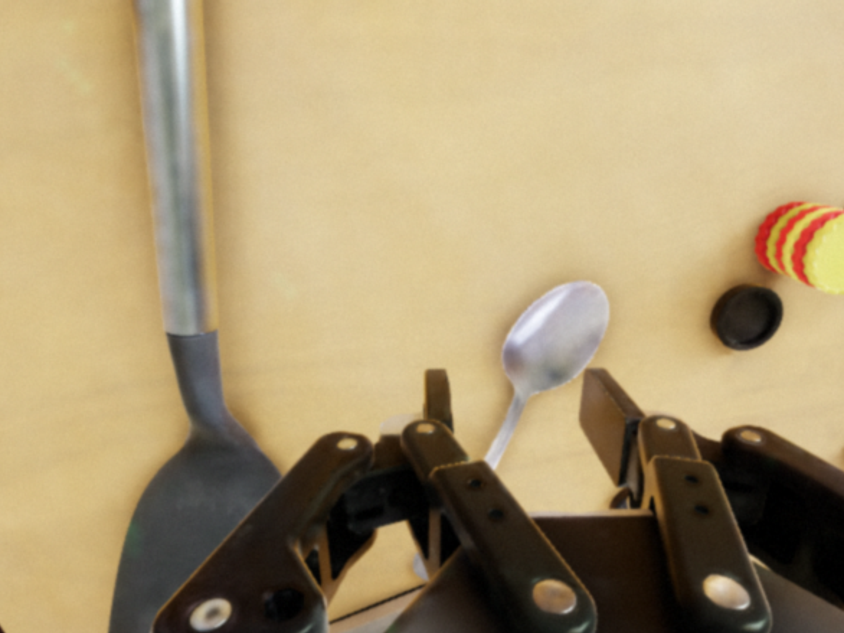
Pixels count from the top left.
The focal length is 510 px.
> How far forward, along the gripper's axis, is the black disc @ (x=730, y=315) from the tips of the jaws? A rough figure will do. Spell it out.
three inches
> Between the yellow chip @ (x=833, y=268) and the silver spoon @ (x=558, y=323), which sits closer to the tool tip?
the silver spoon
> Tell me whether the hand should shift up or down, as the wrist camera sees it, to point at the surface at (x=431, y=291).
up
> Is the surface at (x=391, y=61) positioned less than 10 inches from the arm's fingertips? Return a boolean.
true
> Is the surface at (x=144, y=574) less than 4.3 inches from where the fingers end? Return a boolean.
false
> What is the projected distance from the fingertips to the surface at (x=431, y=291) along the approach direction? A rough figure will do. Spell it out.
three inches
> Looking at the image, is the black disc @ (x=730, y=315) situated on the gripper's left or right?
right
